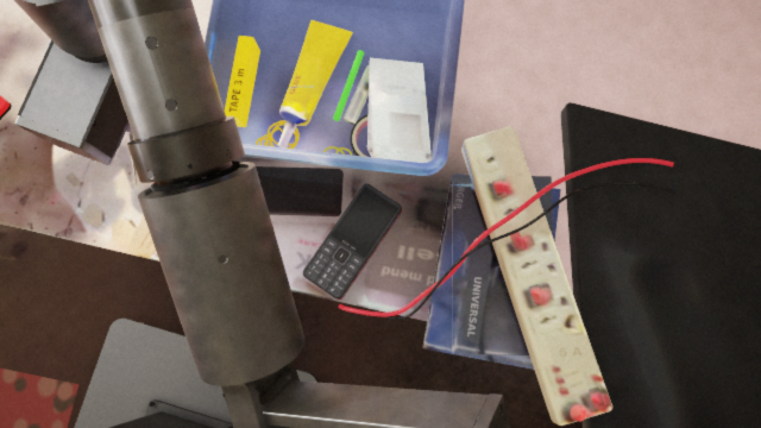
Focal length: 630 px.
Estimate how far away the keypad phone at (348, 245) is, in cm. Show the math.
True size ≈ 11.2 cm
Opposite edges: (320, 287), (385, 194)
Size in pixels = √((385 − 320)² + (287 − 194)²) = 113 px
Depth = focal length × true size ÷ size in pixels = 630 × 11.2 ÷ 113 = 62.4 cm
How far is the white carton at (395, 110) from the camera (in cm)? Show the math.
True size ≈ 5.9 cm
Opposite edges: (368, 110), (426, 110)
Size in pixels = 426 − 368 = 58 px
Depth = focal length × true size ÷ size in pixels = 630 × 5.9 ÷ 58 = 64.1 cm
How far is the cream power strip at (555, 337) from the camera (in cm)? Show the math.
True size ≈ 16.8 cm
Opposite edges: (517, 231), (584, 419)
Size in pixels = √((584 − 517)² + (419 − 231)²) = 200 px
Depth = focal length × true size ÷ size in pixels = 630 × 16.8 ÷ 200 = 52.9 cm
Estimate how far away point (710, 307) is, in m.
0.576
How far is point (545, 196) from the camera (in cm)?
60.3
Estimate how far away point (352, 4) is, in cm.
67.6
